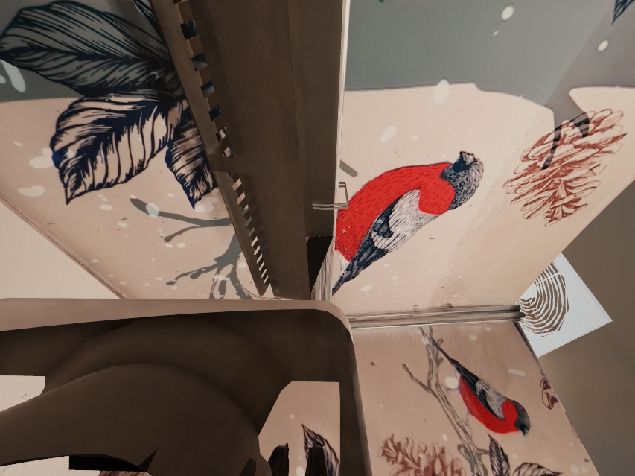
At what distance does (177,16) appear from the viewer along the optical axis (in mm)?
133

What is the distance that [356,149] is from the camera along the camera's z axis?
360mm

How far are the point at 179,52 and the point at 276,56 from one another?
54 millimetres

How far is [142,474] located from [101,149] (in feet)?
1.990

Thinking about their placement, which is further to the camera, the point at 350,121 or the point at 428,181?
the point at 428,181

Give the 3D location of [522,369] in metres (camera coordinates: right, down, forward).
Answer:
(0.510, 0.323, 0.645)

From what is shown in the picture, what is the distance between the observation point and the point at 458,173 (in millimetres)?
403

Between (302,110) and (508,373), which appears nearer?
(302,110)

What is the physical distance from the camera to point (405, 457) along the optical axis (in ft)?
1.794

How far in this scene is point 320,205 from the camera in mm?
346

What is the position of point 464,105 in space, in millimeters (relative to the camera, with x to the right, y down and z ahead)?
(185, -166, 318)

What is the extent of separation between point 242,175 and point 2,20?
0.891ft

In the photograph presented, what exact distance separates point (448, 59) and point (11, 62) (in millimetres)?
432

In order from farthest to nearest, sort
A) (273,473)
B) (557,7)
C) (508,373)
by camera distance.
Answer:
(508,373) > (557,7) > (273,473)

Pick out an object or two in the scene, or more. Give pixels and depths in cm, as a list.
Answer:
- dark hanging basket [278,74]: 13.0 cm

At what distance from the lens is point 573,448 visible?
54.3cm

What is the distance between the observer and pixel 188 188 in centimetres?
40.5

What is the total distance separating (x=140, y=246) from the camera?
497 millimetres
